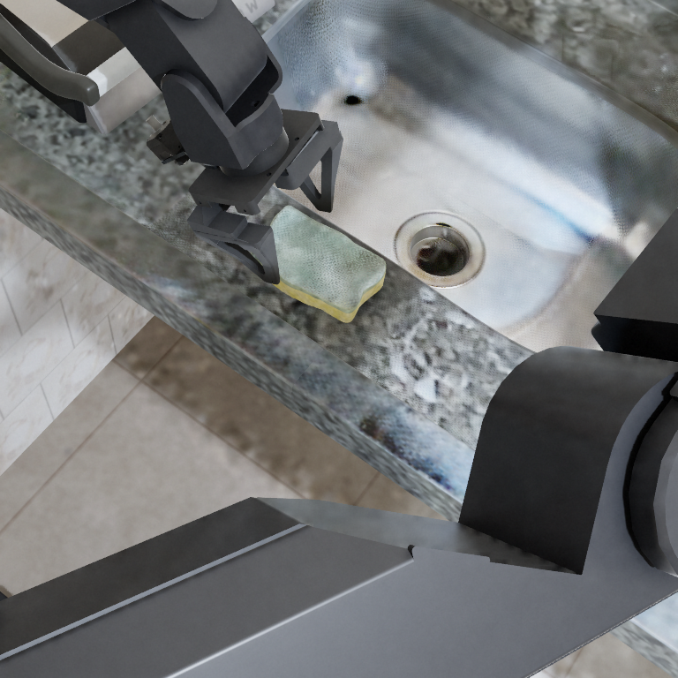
Estimate the distance between the camera and point 426,85. -> 1147 millimetres.
Let me check the distance from point 369,36 to point 416,16. -> 62 millimetres.
Please compute the straight-line distance between point 583,562 and point 426,85. -> 813 millimetres.
